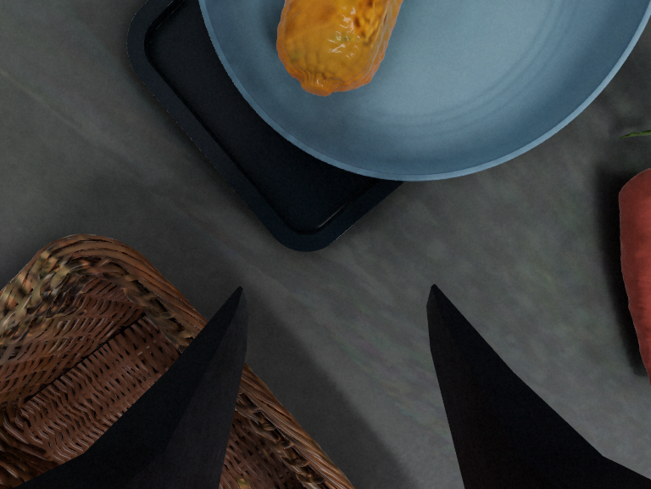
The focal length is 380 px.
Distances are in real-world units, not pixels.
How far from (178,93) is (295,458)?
0.194 meters

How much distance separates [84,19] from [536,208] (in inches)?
10.68

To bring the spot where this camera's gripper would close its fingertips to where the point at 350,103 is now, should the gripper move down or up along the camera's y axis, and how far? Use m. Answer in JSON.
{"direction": "up", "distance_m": 0.089}

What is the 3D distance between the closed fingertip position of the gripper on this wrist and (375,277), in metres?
0.102

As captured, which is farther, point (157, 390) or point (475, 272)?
point (475, 272)

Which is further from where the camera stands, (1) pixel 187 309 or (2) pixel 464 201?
(2) pixel 464 201

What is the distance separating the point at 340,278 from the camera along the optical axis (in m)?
0.226

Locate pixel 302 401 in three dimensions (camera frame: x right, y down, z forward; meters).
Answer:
(-0.015, 0.098, 0.240)

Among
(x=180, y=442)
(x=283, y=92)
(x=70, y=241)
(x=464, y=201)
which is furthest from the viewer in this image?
(x=464, y=201)

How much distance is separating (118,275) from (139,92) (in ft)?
0.370

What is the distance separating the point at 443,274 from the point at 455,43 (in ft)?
0.398

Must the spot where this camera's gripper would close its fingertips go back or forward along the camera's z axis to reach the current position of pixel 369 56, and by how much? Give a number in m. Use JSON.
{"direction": "forward", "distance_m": 0.032}

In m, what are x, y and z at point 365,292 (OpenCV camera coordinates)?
(0.024, 0.028, 0.227)

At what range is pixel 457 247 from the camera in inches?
8.63

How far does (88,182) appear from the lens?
0.227 meters

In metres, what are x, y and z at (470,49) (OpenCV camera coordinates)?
(0.072, -0.097, 0.191)

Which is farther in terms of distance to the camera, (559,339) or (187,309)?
(559,339)

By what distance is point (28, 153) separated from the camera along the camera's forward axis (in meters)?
0.227

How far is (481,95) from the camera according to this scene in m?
0.193

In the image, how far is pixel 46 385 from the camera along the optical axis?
0.243m

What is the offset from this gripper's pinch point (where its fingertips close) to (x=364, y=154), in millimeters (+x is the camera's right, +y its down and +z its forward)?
(15, -61, 66)

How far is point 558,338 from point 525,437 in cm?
17.4

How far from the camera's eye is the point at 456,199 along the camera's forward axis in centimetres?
21.5

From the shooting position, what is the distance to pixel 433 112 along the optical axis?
0.196 metres

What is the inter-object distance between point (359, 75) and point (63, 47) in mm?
175

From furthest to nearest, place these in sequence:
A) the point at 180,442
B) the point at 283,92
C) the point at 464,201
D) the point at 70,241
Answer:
1. the point at 464,201
2. the point at 283,92
3. the point at 70,241
4. the point at 180,442

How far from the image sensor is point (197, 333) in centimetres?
16.7
